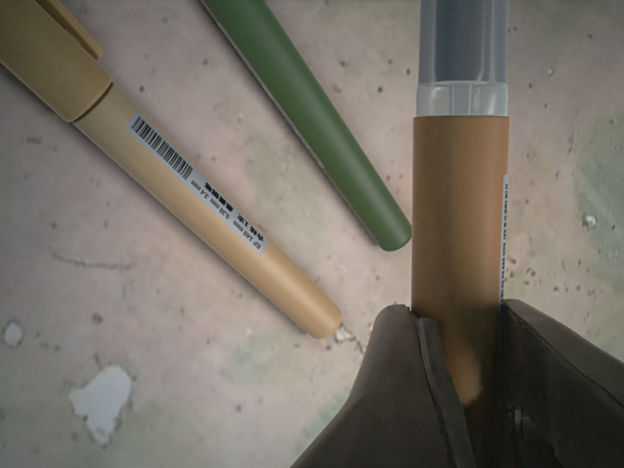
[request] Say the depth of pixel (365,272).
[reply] 0.208 m
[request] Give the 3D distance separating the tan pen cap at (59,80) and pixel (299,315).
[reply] 0.077 m
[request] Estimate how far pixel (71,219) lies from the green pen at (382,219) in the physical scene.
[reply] 0.076 m
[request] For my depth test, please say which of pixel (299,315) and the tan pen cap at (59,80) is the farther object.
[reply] pixel (299,315)
